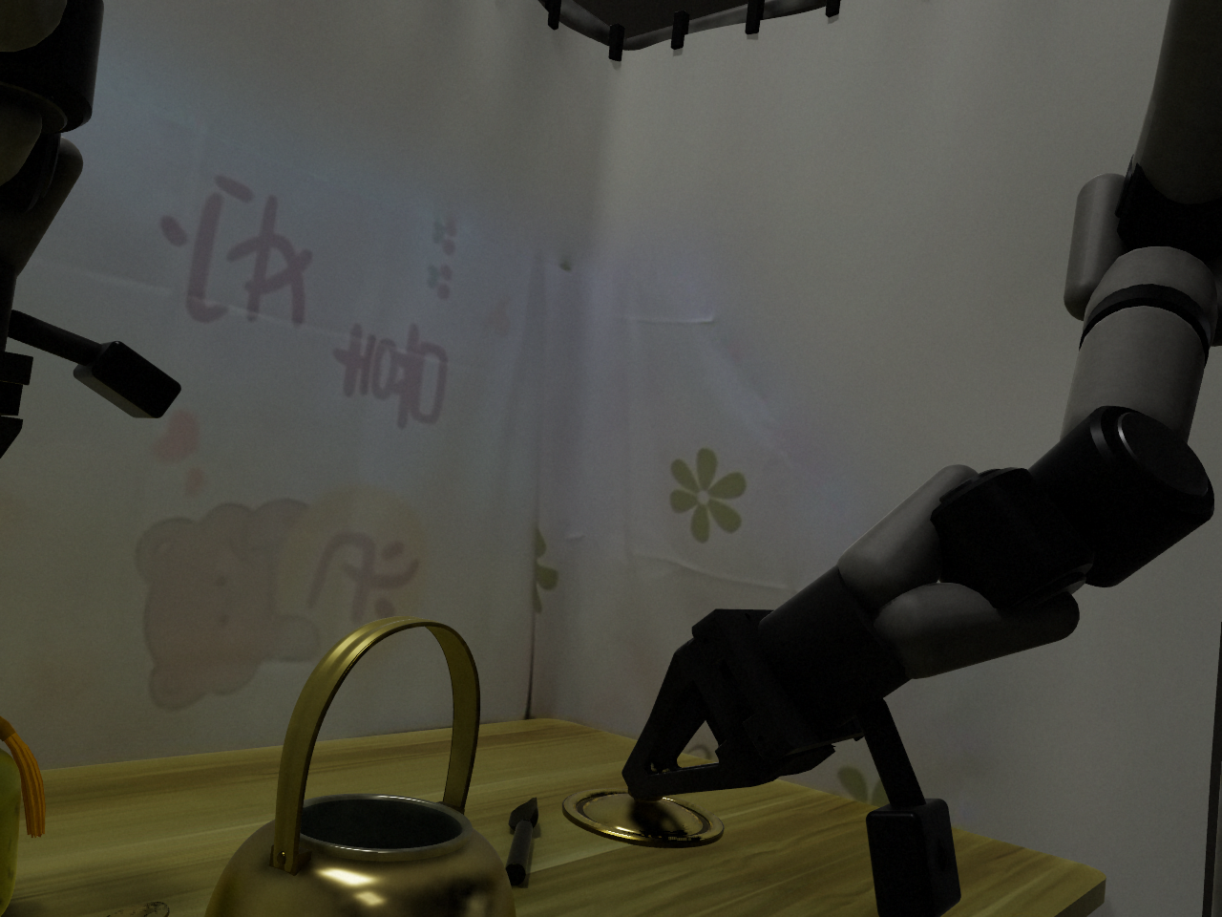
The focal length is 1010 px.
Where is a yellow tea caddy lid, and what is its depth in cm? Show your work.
Location: (22, 759)
Opposite edges: (11, 724), (42, 833)
Apparent size = √((42 - 11)² + (833 - 724)²) = 113 px
Actual size ≈ 5.8 cm
Distance from the camera = focal length · actual size / apparent size = 1010 · 5.8 / 113 = 51.8 cm
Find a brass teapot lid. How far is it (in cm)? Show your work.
Location: (683, 816)
Opposite edges: (562, 803), (723, 833)
Apparent size = √((723 - 562)² + (833 - 803)²) = 164 px
Actual size ≈ 7.7 cm
Distance from the camera = focal length · actual size / apparent size = 1010 · 7.7 / 164 = 47.4 cm
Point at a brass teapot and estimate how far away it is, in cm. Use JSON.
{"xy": [358, 859], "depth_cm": 38.9}
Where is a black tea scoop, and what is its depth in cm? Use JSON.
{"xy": [516, 856], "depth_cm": 63.1}
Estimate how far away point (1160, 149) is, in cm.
58.5
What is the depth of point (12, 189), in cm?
46.3
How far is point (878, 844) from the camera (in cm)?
40.0
